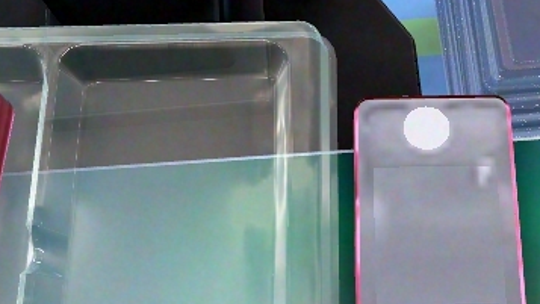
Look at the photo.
### Camera distance of point [501, 262]? Use a full sentence.
Looking through the camera, point [501, 262] is about 20.5 centimeters away.

### Report the depth value at point [356, 210]. Use a full sentence.
Seen from the camera, point [356, 210] lies at a depth of 21.6 centimeters.

### i need the depth for point [437, 260]
Use a full sentence.
Judging by eye, point [437, 260] is 20.8 centimeters from the camera.

### For point [344, 14] and point [422, 256], whose distance to the camera is larger? Use a full sentence.
Of point [344, 14] and point [422, 256], the camera is farther from point [344, 14].

